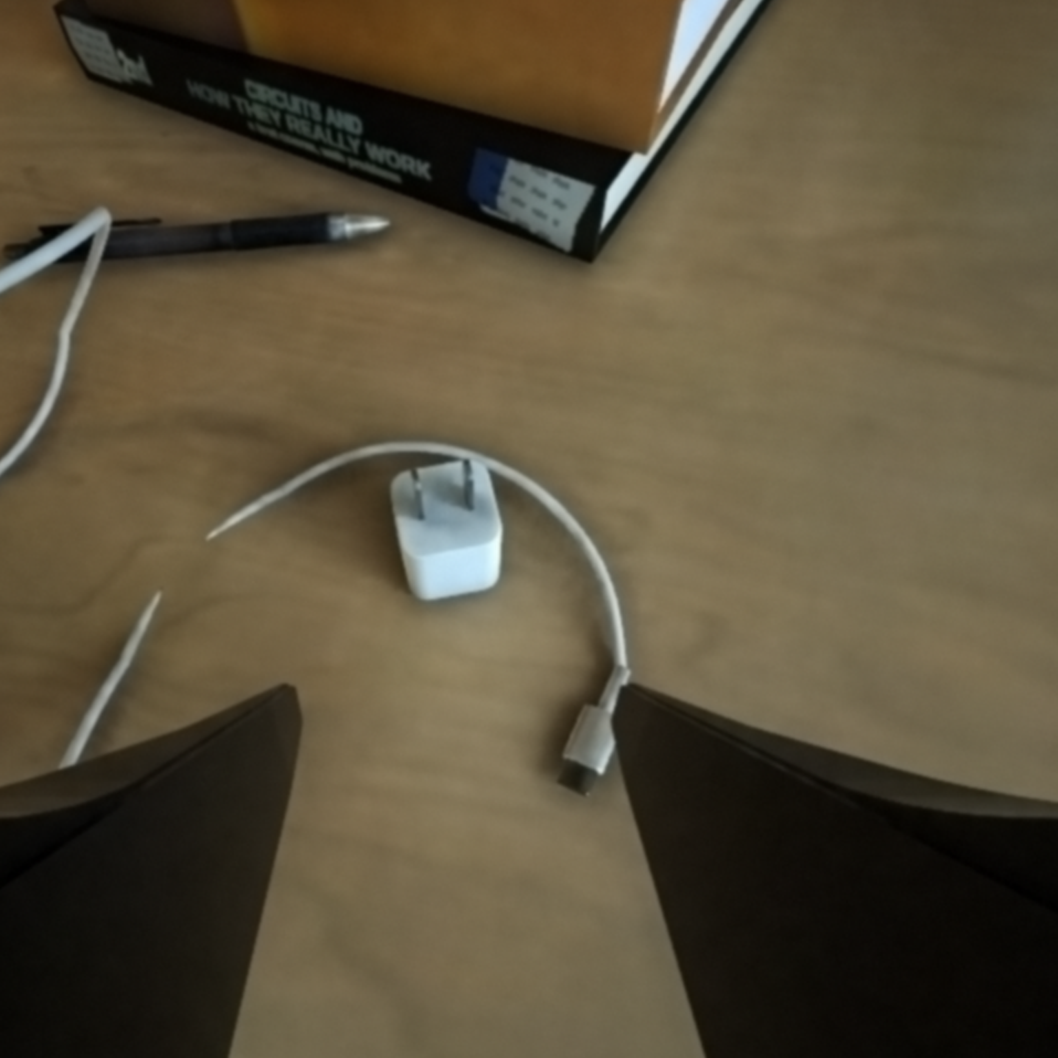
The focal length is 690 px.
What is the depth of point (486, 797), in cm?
17.2
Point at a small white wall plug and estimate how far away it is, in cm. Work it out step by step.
Location: (443, 561)
Opposite edges: (437, 464), (461, 593)
Size in the image = sqrt((461 - 437)^2 + (593 - 464)^2) = 131 px
Real size: about 3.6 cm
Distance = focal length * real size / size in the image = 690 * 3.6 / 131 = 19.0 cm
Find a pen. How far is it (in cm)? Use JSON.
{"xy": [200, 240], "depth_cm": 25.4}
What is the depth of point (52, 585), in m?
0.206
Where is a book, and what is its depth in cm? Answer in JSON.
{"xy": [426, 159], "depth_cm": 24.7}
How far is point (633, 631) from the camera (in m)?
0.187
